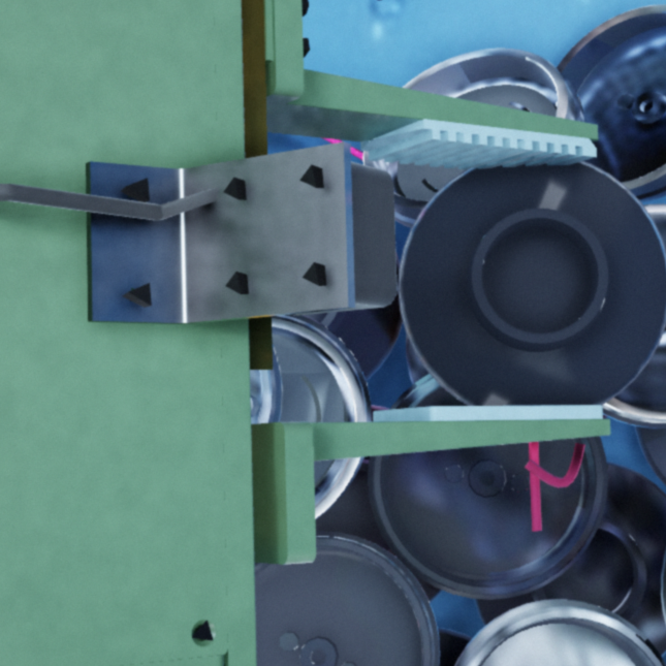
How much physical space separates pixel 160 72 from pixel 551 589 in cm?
19.7

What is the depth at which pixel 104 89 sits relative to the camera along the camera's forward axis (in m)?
0.26

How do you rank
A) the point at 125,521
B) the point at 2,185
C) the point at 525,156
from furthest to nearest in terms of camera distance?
the point at 525,156
the point at 125,521
the point at 2,185

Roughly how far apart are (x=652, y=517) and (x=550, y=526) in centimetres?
3.3

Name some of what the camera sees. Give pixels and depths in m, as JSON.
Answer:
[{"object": "black housing", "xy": [542, 308], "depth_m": 0.336}]

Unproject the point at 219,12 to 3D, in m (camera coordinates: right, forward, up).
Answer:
(-0.020, 0.275, 0.058)

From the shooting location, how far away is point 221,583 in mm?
265

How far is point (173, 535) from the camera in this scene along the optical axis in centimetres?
26.1

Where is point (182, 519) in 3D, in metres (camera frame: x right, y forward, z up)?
(-0.026, 0.262, -0.032)

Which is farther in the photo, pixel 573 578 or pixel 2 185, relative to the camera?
pixel 573 578

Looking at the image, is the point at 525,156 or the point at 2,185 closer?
the point at 2,185

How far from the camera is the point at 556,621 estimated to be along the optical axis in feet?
1.26

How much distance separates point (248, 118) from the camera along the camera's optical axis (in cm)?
28.0

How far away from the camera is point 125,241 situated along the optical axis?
0.26 meters

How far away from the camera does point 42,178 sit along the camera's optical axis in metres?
0.26

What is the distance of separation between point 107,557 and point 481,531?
153mm

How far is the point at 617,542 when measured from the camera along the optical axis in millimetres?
402
